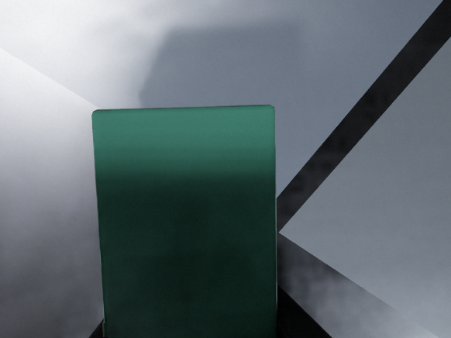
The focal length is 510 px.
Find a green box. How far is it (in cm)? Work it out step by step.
Pixel: (203, 260)
Edges: (103, 304), (277, 303)
Size in the image = √((277 − 103)² + (304 − 303)²) = 174 px
True size ≈ 3.1 cm
Depth = focal length × true size ÷ size in the image = 510 × 3.1 ÷ 174 = 9.1 cm
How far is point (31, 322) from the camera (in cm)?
16.4
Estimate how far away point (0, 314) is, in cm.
16.2
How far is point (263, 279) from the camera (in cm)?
8.8
